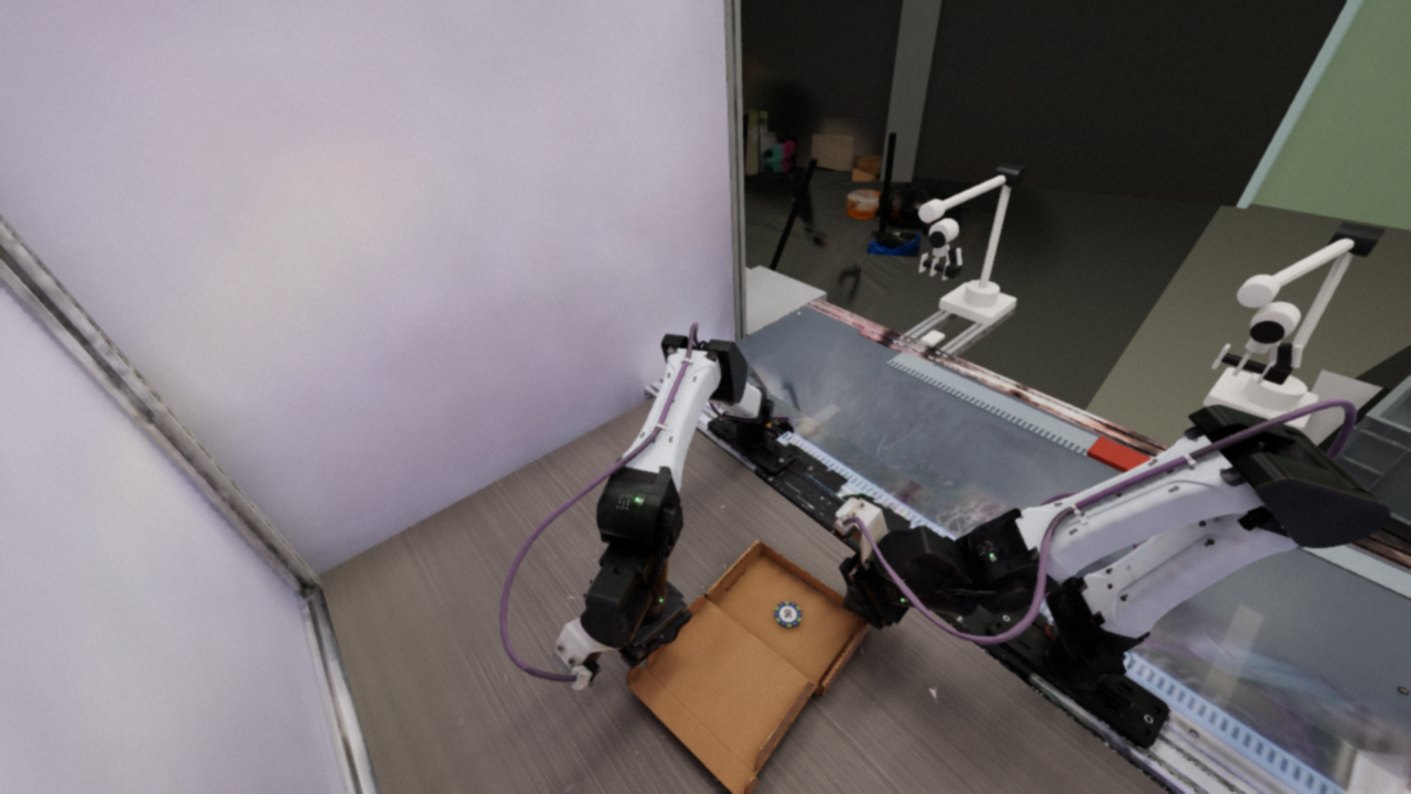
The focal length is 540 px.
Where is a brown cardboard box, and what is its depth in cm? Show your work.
Location: (697, 680)
Edges: (681, 741), (825, 585)
Size in pixels = sqrt((825 - 681)^2 + (741 - 585)^2) = 212 px
Real size ≈ 29.8 cm
Distance = focal length * real size / size in pixels = 540 * 29.8 / 212 = 75.9 cm
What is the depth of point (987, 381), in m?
1.213
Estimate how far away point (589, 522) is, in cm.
96.9
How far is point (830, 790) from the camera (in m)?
0.633
